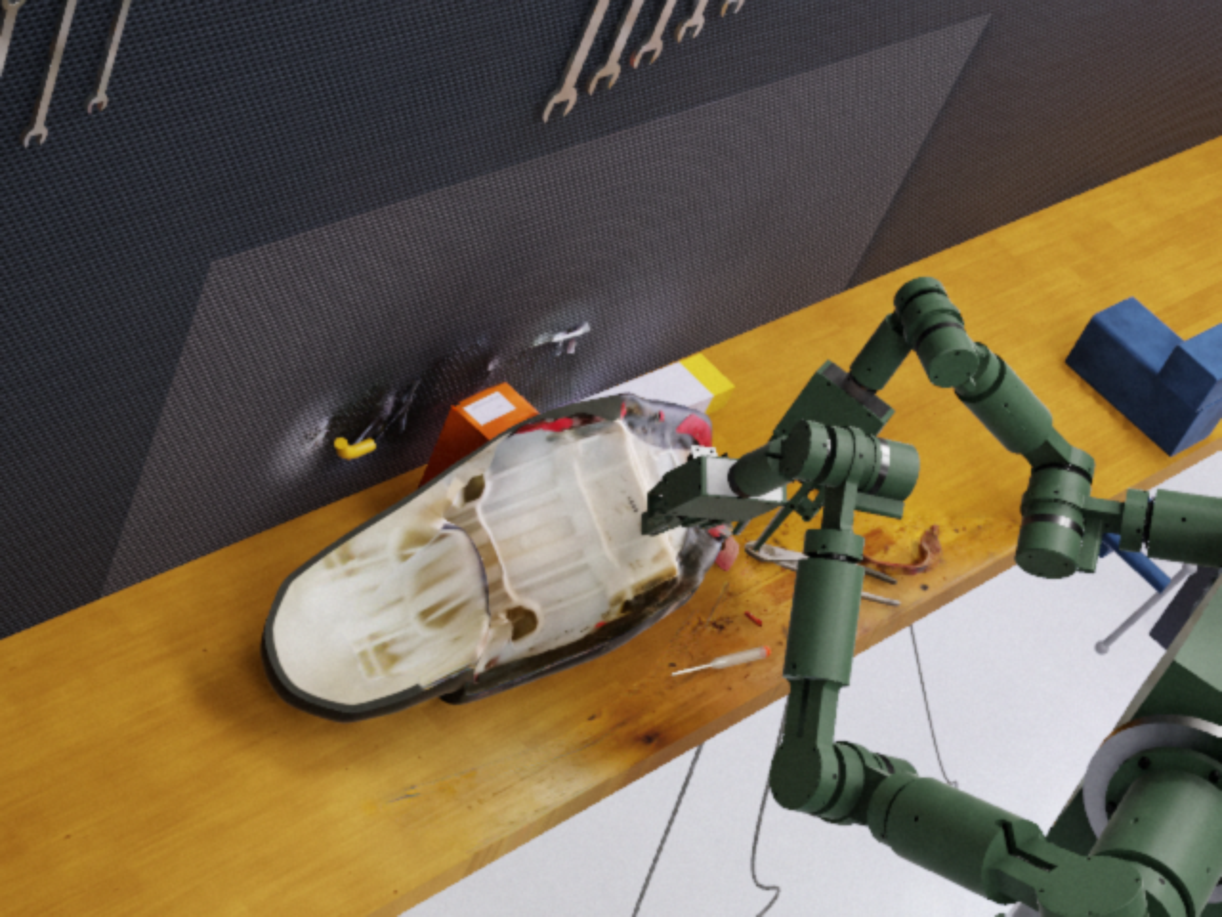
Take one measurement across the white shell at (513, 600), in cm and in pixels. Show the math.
Real size ≈ 23.0 cm
Opposite edges: (447, 468), (550, 674)
Size in the image = √((550 − 447)² + (674 − 468)²) = 230 px
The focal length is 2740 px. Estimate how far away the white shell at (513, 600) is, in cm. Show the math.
Depth = focal length × real size ÷ size in the image = 2740 × 23.0 ÷ 230 = 274.0 cm
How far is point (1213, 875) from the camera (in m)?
2.374
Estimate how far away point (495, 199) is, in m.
2.715
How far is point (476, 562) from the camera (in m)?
2.719
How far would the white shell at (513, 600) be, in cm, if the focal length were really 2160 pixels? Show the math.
Depth = focal length × real size ÷ size in the image = 2160 × 23.0 ÷ 230 = 216.0 cm
